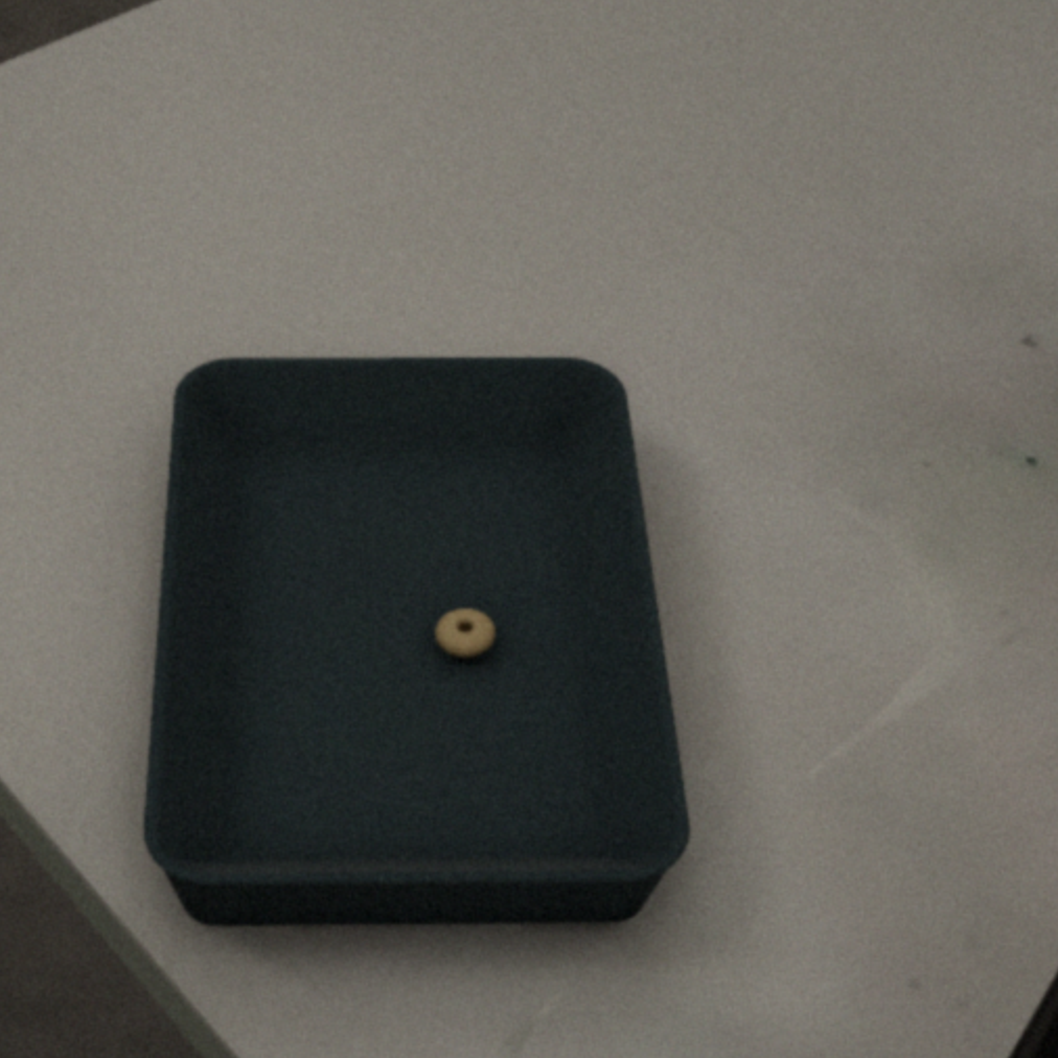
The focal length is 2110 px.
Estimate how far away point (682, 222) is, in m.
0.819
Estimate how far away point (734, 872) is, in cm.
61.0
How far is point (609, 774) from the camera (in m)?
0.611
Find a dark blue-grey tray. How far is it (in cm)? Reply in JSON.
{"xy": [463, 494], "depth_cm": 70.0}
